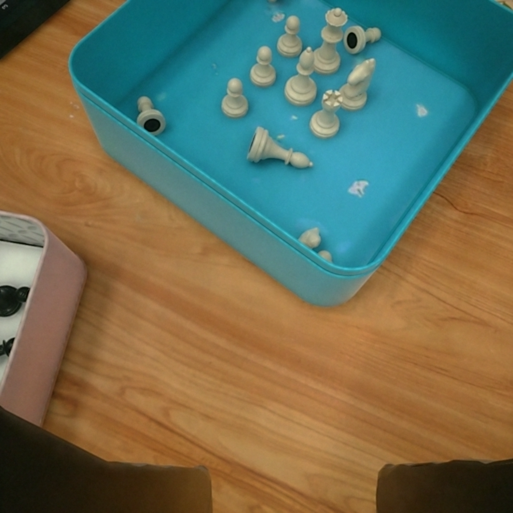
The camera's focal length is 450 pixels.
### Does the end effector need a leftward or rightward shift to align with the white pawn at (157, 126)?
Looks like left.

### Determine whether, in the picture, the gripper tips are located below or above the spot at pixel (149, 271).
In the picture, the gripper tips are below the spot at pixel (149, 271).

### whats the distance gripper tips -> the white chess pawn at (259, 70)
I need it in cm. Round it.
I'd put it at 25 cm.

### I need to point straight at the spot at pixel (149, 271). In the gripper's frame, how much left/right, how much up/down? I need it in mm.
The sideways and vertical offset from the gripper's axis to the spot at pixel (149, 271) is 65 mm to the left and 14 mm down.

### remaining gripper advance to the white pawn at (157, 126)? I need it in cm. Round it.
21 cm along the approach axis.

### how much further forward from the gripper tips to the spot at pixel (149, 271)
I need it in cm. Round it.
The spot at pixel (149, 271) is 17 cm ahead.

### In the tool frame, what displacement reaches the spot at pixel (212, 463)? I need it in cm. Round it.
You'd move 3 cm to the left, 9 cm down and 11 cm forward.

